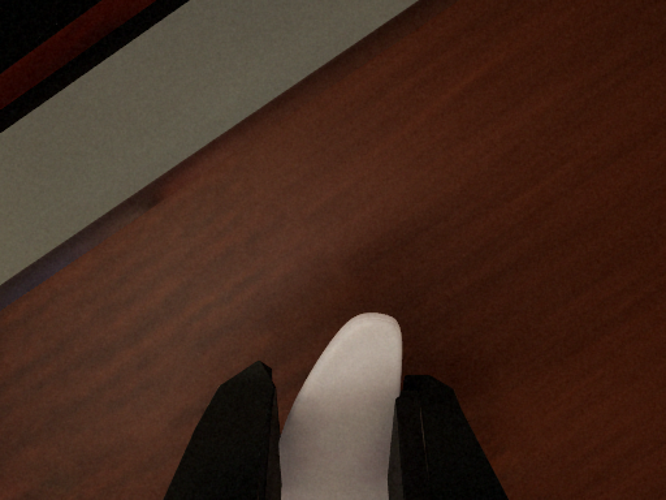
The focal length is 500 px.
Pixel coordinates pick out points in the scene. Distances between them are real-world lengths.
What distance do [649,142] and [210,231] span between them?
13.5 cm

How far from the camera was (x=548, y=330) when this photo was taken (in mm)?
157

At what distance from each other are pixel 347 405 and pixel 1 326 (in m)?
0.127

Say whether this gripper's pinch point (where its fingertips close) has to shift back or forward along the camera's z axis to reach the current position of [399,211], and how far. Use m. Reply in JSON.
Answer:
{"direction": "forward", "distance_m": 0.055}

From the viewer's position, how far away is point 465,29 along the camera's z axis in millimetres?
147

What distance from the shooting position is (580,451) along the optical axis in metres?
0.161

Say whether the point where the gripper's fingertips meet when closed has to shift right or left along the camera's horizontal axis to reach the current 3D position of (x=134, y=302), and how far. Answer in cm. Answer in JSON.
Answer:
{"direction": "left", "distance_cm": 6.2}

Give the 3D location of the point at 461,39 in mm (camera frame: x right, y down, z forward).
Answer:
(38, -62, 148)

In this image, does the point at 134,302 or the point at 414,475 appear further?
the point at 134,302

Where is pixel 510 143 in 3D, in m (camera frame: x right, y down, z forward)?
(0.053, -0.032, 0.151)

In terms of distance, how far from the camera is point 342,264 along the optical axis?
0.508 feet

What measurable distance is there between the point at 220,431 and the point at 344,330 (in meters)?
0.025

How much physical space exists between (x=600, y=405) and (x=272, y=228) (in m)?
0.117

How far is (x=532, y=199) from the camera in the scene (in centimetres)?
15.3

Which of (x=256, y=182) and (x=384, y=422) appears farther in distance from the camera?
(x=256, y=182)

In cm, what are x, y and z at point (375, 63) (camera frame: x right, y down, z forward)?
(1.2, -5.5, 14.9)

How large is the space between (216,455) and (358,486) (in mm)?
37

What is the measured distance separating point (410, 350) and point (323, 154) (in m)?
0.067

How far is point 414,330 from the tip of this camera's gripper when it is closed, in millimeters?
64

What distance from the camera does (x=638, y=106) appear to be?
150mm

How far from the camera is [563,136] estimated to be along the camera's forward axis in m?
0.151

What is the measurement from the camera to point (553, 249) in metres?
0.154

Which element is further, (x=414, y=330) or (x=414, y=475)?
(x=414, y=330)

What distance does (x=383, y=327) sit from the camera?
78 mm

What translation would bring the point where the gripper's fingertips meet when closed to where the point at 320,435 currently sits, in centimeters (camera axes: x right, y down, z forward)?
(-0.2, 0.3, -0.7)
